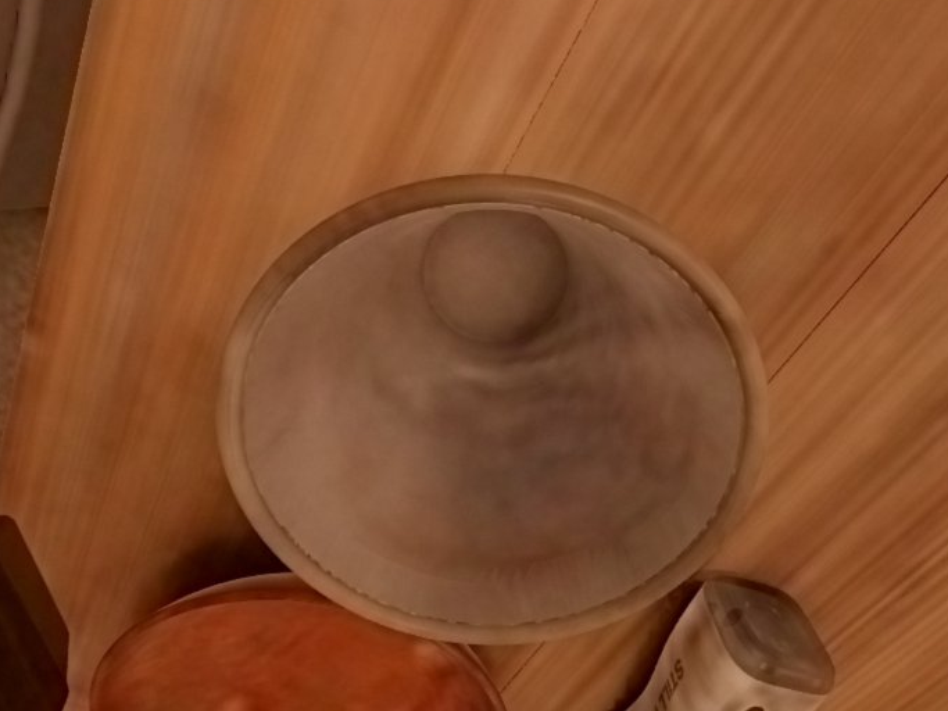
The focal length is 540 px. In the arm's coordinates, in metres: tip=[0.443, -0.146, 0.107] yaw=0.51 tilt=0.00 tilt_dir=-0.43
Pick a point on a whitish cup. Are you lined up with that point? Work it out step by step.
Whitish cup: at (428, 364)
Spot straight below the gripper: (506, 282)
Error right in the picture ~ -0.029 m
Error up in the picture ~ -0.021 m
Picture right, in the arm's axes = (cos(yaw), sin(yaw)) = (cos(0.51), sin(0.51)) = (0.873, 0.488)
Picture up, in the arm's axes = (-sin(yaw), cos(yaw)) = (-0.488, 0.873)
Move = error right * picture right + error up * picture up = -0.029 * (0.873, 0.488) + (-0.021) * (-0.488, 0.873) = (-0.015, -0.032) m
Target = tip + move = (0.443, -0.146) + (-0.015, -0.032) = (0.428, -0.178) m
Length of the move = sqrt((-0.015)**2 + (-0.032)**2) = 0.035 m
Lined up (within 0.02 m)? 0.035 >= 0.02, so no
